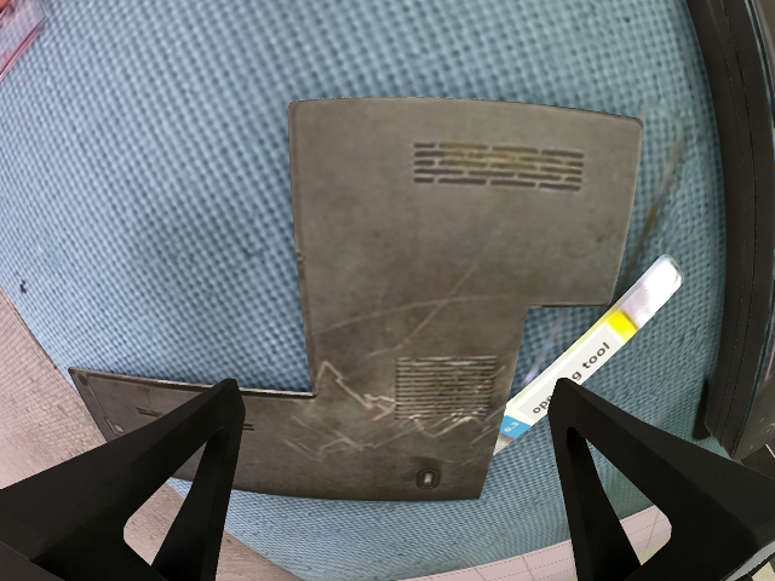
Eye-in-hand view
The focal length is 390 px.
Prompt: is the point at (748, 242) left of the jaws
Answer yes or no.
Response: no

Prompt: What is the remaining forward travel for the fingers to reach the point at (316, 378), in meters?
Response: 0.026

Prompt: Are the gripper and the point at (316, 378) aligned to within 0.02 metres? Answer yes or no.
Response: no

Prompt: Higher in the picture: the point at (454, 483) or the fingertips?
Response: the fingertips

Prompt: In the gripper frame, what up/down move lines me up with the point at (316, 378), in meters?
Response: down: 0.015

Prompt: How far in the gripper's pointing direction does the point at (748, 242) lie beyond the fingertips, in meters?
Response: 0.016

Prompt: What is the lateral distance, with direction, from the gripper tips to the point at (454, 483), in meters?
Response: right: 0.029

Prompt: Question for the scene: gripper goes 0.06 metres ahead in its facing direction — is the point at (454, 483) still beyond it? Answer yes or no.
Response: no

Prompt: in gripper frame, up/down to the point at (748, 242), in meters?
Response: up: 0.047

